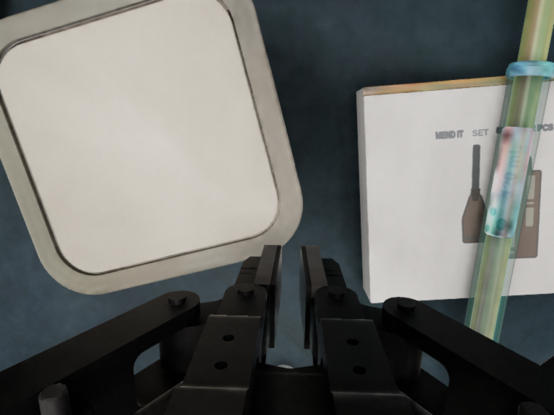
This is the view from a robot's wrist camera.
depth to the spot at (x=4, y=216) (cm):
37.4
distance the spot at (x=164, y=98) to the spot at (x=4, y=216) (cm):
27.8
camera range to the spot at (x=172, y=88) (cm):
18.7
